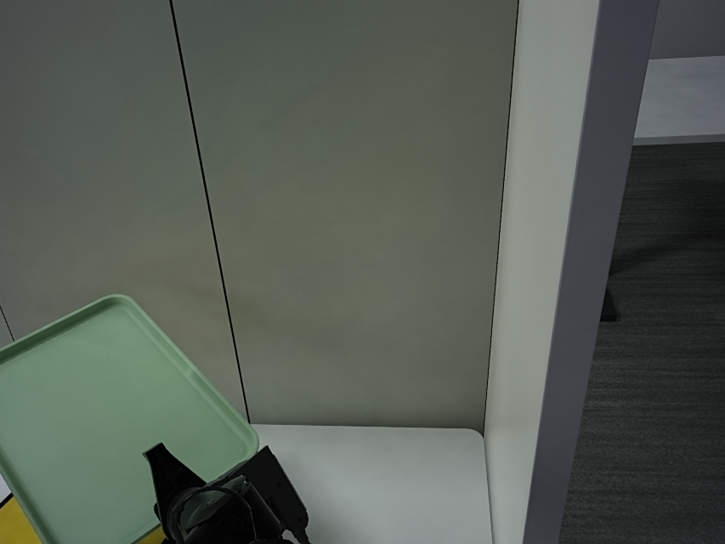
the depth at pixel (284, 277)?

1085 mm

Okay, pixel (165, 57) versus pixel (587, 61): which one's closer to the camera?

pixel (587, 61)

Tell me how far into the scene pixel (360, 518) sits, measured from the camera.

1087 mm

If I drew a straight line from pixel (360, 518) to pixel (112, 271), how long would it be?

539 mm

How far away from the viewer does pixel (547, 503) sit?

725 mm

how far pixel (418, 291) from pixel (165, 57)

486 mm

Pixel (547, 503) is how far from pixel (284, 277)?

522 mm

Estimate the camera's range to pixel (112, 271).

1103 mm

